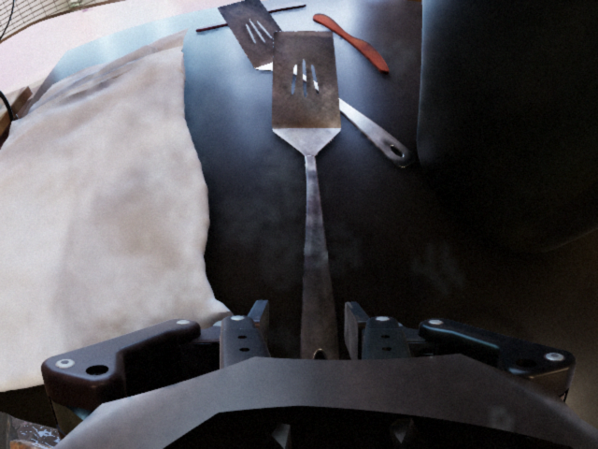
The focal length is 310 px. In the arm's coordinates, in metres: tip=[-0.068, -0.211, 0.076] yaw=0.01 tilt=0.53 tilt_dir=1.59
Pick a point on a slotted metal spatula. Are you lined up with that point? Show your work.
Slotted metal spatula: pixel (264, 59)
Going straight down, the gripper lands at: (306, 324)
Gap right in the picture ≈ -0.041 m
Gap up in the picture ≈ 0.262 m
Picture right, in the arm's axes = (cos(yaw), sin(yaw)) = (cos(0.01), sin(0.01)) = (1.000, 0.010)
Picture up, in the arm's axes = (-sin(yaw), cos(yaw)) = (-0.010, 1.000)
Move = gap right × picture right + gap up × picture up = -0.041 × (1.000, 0.010) + 0.262 × (-0.010, 1.000) = (-0.044, 0.262) m
New position = tip + move = (-0.068, -0.211) + (-0.044, 0.262) = (-0.112, 0.051) m
Distance to move = √((-0.044)² + 0.262²) = 0.266 m
Lined up (within 0.02 m)? 0.266 ≥ 0.02, so no
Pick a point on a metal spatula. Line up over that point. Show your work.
Metal spatula: pixel (323, 120)
Going straight down, the gripper lands at: (306, 324)
Gap right in the picture ≈ 0.015 m
Gap up in the picture ≈ 0.157 m
Picture right, in the arm's axes = (cos(yaw), sin(yaw)) = (cos(0.01), sin(0.01)) = (1.000, 0.010)
Picture up, in the arm's axes = (-sin(yaw), cos(yaw)) = (-0.010, 1.000)
Move = gap right × picture right + gap up × picture up = 0.015 × (1.000, 0.010) + 0.157 × (-0.010, 1.000) = (0.013, 0.157) m
New position = tip + move = (-0.068, -0.211) + (0.013, 0.157) = (-0.055, -0.054) m
Distance to move = √(0.013² + 0.157²) = 0.158 m
Lined up already (within 0.02 m)? 0.158 ≥ 0.02, so no
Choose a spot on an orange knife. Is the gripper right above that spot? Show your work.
Orange knife: pixel (369, 50)
Going straight down, the gripper lands at: (306, 324)
Gap right in the picture ≈ 0.075 m
Gap up in the picture ≈ 0.293 m
Picture right, in the arm's axes = (cos(yaw), sin(yaw)) = (cos(0.01), sin(0.01)) = (1.000, 0.010)
Picture up, in the arm's axes = (-sin(yaw), cos(yaw)) = (-0.010, 1.000)
Move = gap right × picture right + gap up × picture up = 0.075 × (1.000, 0.010) + 0.293 × (-0.010, 1.000) = (0.072, 0.294) m
New position = tip + move = (-0.068, -0.211) + (0.072, 0.294) = (0.004, 0.083) m
Distance to move = √(0.072² + 0.294²) = 0.303 m
Lined up (within 0.02 m)? 0.303 ≥ 0.02, so no
